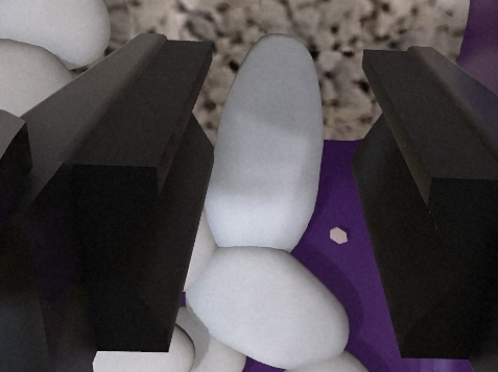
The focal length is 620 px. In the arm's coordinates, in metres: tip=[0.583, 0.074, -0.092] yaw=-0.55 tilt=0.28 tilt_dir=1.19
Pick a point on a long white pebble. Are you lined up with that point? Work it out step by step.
Long white pebble: at (267, 90)
Where the gripper would land: (286, 109)
Gap right in the picture ~ -0.003 m
Gap up in the picture ~ 0.004 m
Picture right, in the arm's axes = (cos(yaw), sin(yaw)) = (cos(-0.55), sin(-0.55)) = (0.853, -0.523)
Picture up, in the arm's axes = (-sin(yaw), cos(yaw)) = (0.523, 0.853)
Move = gap right * picture right + gap up * picture up = -0.003 * (0.853, -0.523) + 0.004 * (0.523, 0.853) = (0.000, 0.005) m
Target = tip + move = (0.583, 0.074) + (0.000, 0.005) = (0.583, 0.079) m
Distance to move = sqrt(0.000**2 + 0.005**2) = 0.005 m
Lined up (within 0.02 m)? 0.005 < 0.02, so yes
